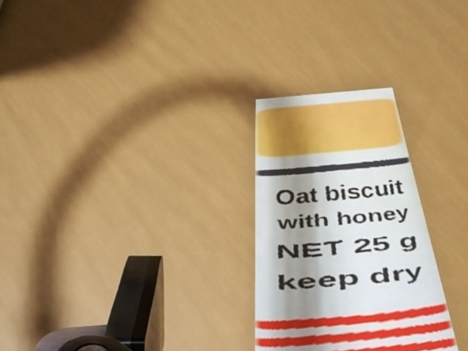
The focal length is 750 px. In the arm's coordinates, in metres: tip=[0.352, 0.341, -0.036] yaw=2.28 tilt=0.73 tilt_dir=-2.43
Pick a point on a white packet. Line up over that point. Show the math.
White packet: at (340, 207)
Going straight down, the gripper lands at: (344, 306)
Offset right in the picture: about 0.001 m
Offset up in the picture: about 0.032 m
Picture right, in the arm's axes = (cos(yaw), sin(yaw)) = (cos(2.28), sin(2.28)) = (-0.651, 0.759)
Picture up, in the arm's axes = (-sin(yaw), cos(yaw)) = (-0.759, -0.651)
Move = offset right * picture right + offset up * picture up = 0.001 * (-0.651, 0.759) + 0.032 * (-0.759, -0.651) = (-0.025, -0.020) m
Target = tip + move = (0.352, 0.341) + (-0.025, -0.020) = (0.327, 0.321) m
Distance to move = sqrt((-0.025)^2 + (-0.020)^2) = 0.032 m
Lined up to begin with (within 0.02 m)? 0.032 >= 0.02, so no
